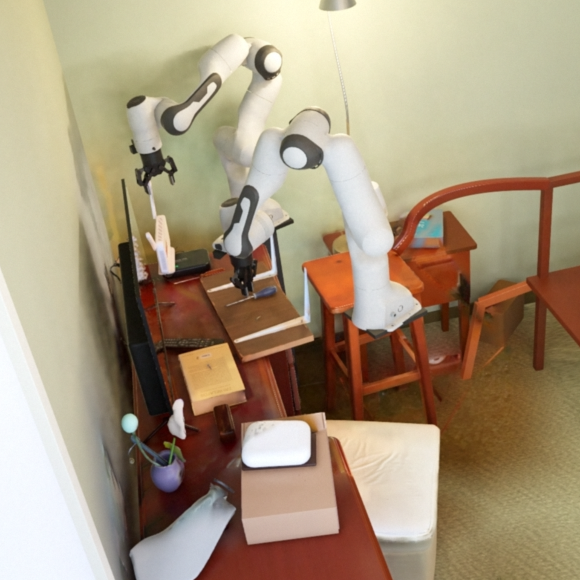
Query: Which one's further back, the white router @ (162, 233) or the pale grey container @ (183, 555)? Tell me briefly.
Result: The white router, by depth.
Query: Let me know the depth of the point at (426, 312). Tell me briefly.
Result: 269 cm, roughly.
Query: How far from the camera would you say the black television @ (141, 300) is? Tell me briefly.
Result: Around 209 cm.
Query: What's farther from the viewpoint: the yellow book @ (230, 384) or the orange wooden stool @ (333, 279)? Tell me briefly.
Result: That's the orange wooden stool.
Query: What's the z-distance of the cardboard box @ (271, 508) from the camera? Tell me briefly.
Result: 198 cm.
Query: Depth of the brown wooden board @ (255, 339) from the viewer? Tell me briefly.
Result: It's 265 cm away.
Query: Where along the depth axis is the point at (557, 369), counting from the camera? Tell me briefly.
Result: Around 364 cm.
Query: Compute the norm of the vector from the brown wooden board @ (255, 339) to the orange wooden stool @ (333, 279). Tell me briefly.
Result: 51 cm or so.
